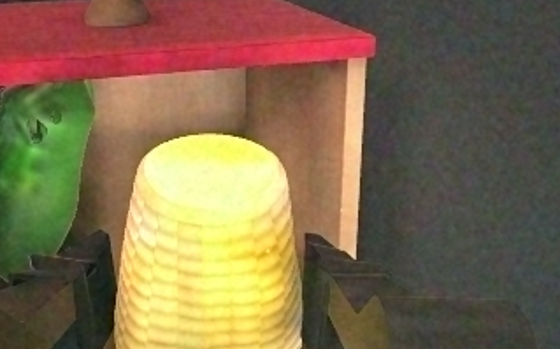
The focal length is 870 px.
Comparing how far the surface at (x=434, y=100) and the surface at (x=227, y=320) are from the camera, the farther is the surface at (x=434, y=100).
In this photo, of the surface at (x=25, y=170) and the surface at (x=448, y=269), the more distant one is the surface at (x=448, y=269).
distance from the surface at (x=25, y=170) to the surface at (x=448, y=163) is roughly 7.2 inches
The photo places the surface at (x=448, y=163) at a depth of 14.6 inches.
